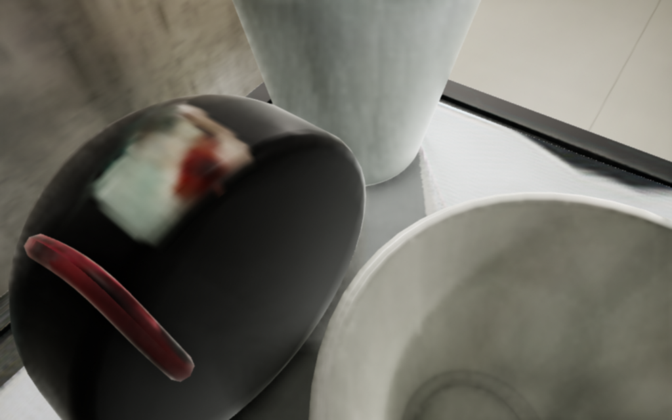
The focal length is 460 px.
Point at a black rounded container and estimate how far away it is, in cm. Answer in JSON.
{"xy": [228, 199], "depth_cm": 9.2}
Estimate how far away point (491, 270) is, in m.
0.119
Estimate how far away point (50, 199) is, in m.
0.095
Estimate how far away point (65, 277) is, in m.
0.065
